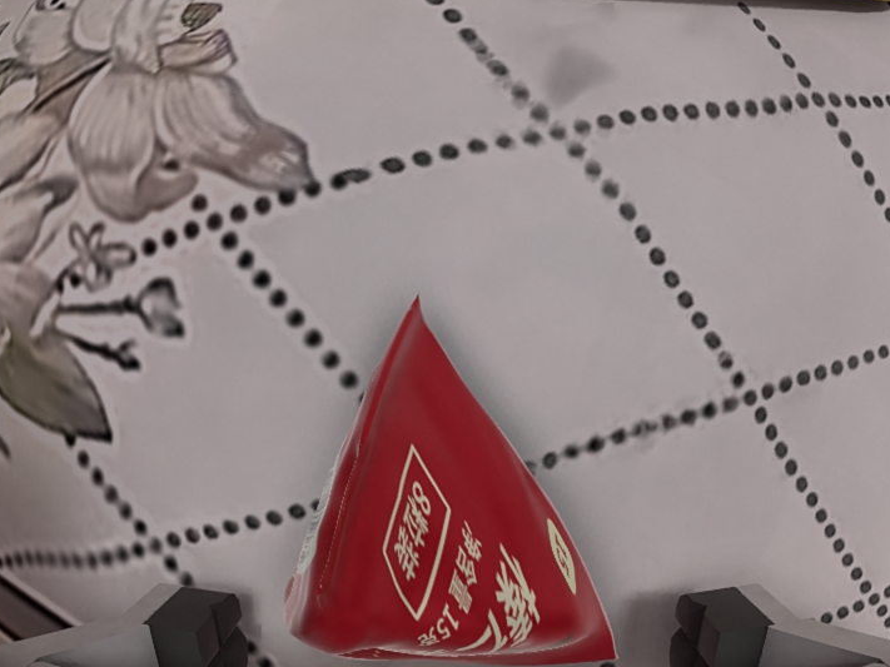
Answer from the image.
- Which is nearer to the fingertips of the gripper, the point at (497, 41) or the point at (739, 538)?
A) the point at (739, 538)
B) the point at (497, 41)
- A
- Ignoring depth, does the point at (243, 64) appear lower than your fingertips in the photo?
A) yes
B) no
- B
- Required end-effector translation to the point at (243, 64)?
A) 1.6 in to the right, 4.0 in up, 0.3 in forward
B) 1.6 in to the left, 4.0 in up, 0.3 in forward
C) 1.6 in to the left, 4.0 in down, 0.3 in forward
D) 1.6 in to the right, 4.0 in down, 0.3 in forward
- B
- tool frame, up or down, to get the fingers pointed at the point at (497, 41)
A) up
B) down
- A
